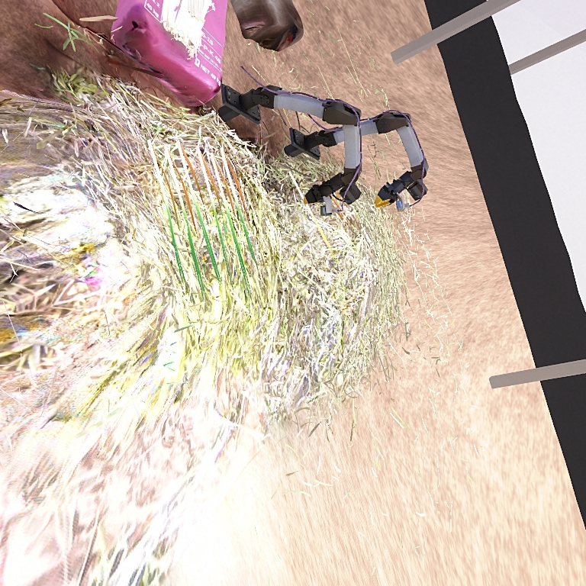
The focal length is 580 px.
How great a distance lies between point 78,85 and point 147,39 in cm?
28.0

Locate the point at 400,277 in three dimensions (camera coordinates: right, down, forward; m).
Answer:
(0.622, -0.090, 3.333)

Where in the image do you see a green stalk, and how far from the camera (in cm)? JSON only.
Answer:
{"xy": [172, 235], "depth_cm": 161.8}

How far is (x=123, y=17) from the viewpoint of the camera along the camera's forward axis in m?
1.82

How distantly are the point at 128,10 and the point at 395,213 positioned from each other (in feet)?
7.01

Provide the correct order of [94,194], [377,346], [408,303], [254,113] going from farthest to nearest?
[408,303] > [377,346] > [254,113] > [94,194]

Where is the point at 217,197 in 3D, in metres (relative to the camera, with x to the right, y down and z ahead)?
(-0.241, -0.304, 1.839)

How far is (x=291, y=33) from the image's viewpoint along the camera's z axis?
2.75 metres

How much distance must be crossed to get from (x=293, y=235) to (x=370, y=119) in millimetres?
595

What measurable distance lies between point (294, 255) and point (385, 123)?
66.0 centimetres

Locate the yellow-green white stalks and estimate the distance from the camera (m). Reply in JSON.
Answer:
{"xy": [175, 17], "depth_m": 1.860}

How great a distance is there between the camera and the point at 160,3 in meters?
1.89

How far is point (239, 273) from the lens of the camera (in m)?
1.90

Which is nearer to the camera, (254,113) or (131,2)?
(131,2)

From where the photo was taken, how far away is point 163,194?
1.63 metres

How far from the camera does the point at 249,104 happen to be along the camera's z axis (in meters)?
2.21

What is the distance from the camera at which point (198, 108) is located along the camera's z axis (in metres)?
2.16

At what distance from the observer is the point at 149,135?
1.80m
